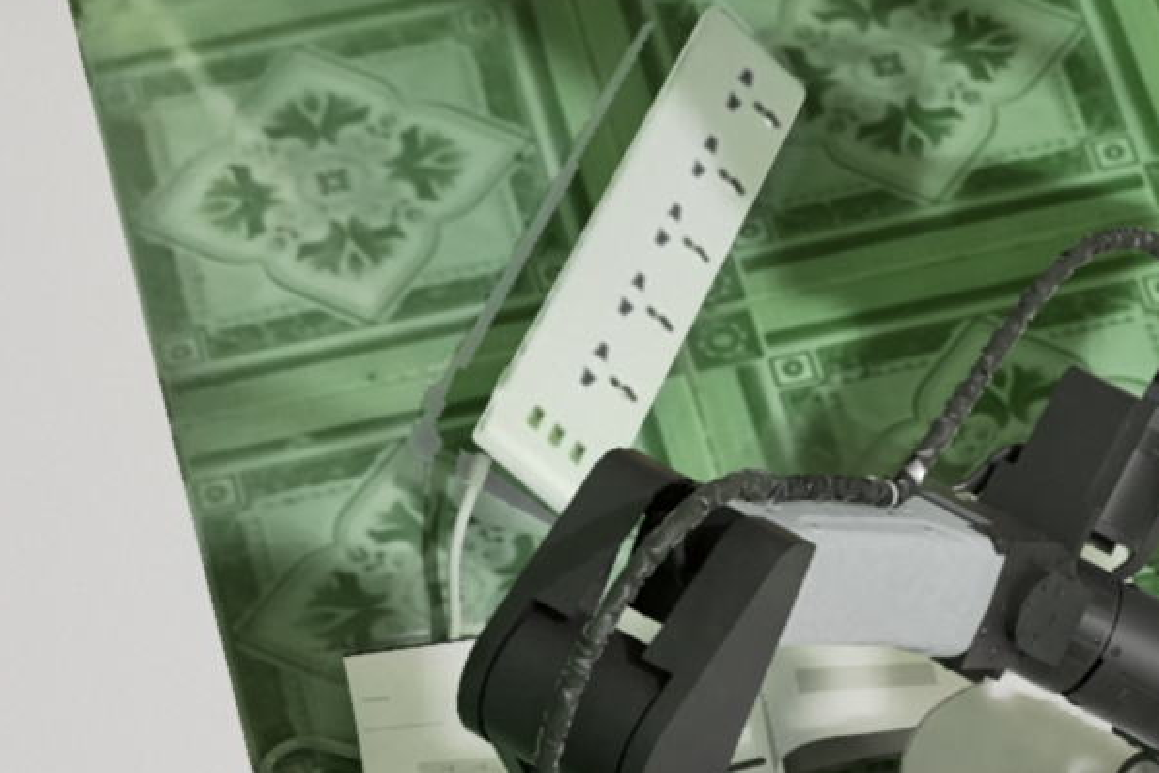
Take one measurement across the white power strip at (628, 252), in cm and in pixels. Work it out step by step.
Physical span ≈ 7.2 cm
Endpoints: (584, 228), (705, 295)
Span in pixels = √((705 - 584)² + (295 - 228)²) = 138 px
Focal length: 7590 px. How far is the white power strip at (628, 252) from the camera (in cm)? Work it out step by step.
Distance = focal length · physical span / span in pixels = 7590 · 7.2 / 138 = 396.0 cm
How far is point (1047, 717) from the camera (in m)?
3.403
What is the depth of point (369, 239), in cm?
400.7
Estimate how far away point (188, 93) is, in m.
4.092
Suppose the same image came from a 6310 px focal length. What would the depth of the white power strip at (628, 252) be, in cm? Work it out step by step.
Distance = focal length · physical span / span in pixels = 6310 · 7.2 / 138 = 329.2 cm
